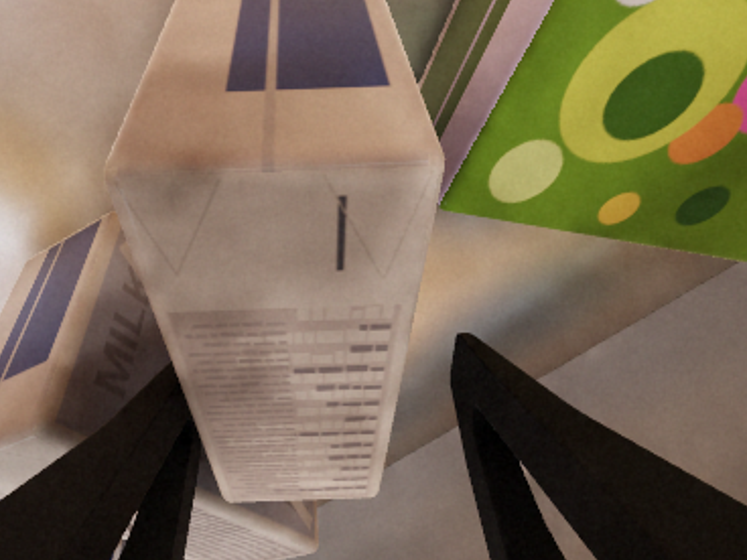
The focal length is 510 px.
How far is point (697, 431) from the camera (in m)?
0.158
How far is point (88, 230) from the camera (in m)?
0.142
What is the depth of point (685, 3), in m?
0.072
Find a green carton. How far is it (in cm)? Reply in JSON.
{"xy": [662, 78], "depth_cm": 8.0}
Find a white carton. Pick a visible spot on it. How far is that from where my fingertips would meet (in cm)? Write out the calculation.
Where the fingertips would meet: at (327, 364), depth ≈ 11.1 cm
White carton: at (285, 108), depth ≈ 6.4 cm
Ahead = object depth - fingertip depth = 6.4 - 11.1 = -4.7 cm
Right of the fingertips ≈ -0.7 cm
Down from the fingertips ≈ -4.5 cm
Total distance = √(ahead² + right² + down²) = √((-4.7)² + (-0.7)² + (-4.5)²) = 6.5 cm
